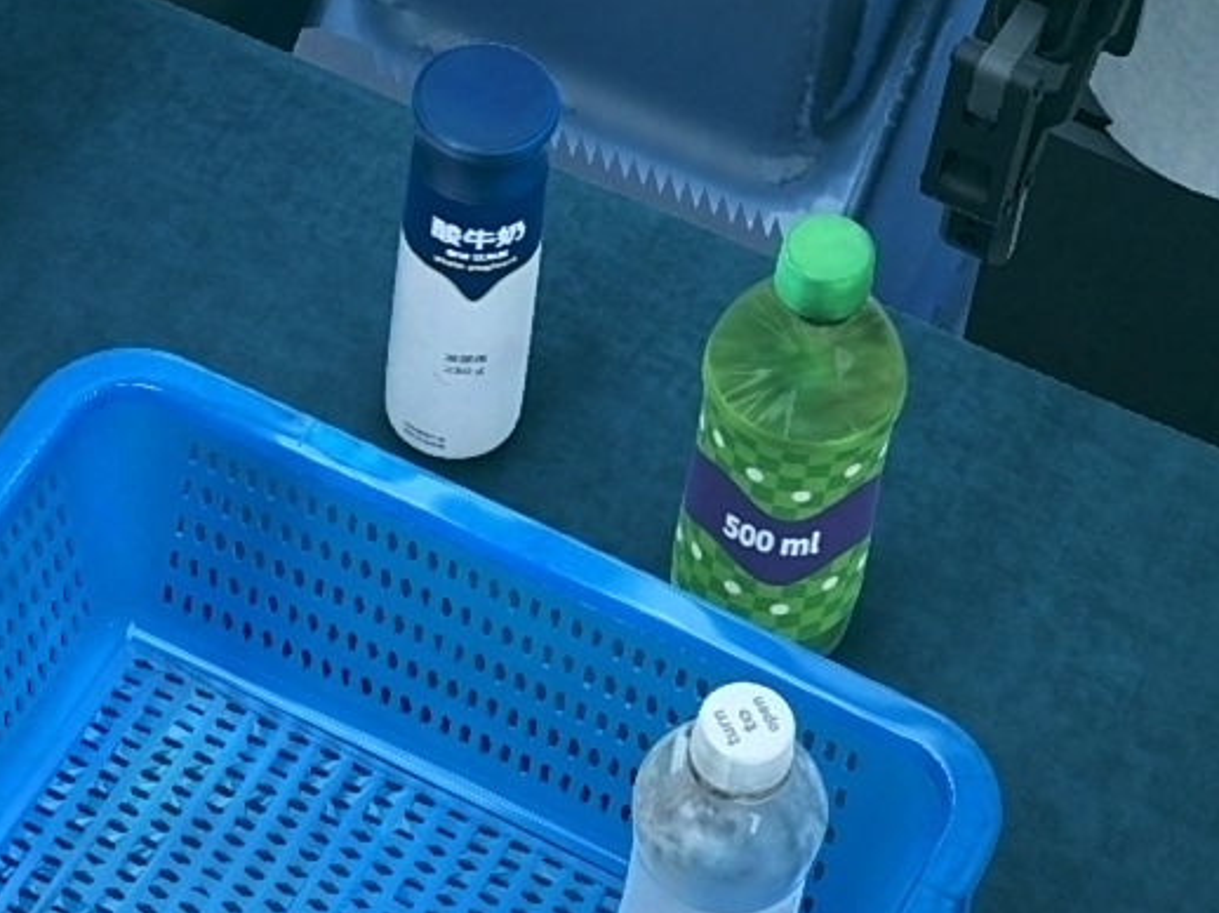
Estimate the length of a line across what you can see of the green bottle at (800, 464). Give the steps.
Real size ≈ 6.2 cm
Opposite edges: (696, 439), (879, 483)
Size in the image = √((879 − 696)² + (483 − 439)²) = 188 px
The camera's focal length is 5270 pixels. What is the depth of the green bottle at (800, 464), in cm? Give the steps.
Distance from the camera = focal length × real size ÷ size in the image = 5270 × 6.2 ÷ 188 = 173.8 cm
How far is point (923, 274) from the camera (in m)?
2.330
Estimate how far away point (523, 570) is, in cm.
170.6
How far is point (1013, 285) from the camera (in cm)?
203.9
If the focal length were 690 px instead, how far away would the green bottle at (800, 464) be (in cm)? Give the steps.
Distance from the camera = focal length × real size ÷ size in the image = 690 × 6.2 ÷ 188 = 22.8 cm
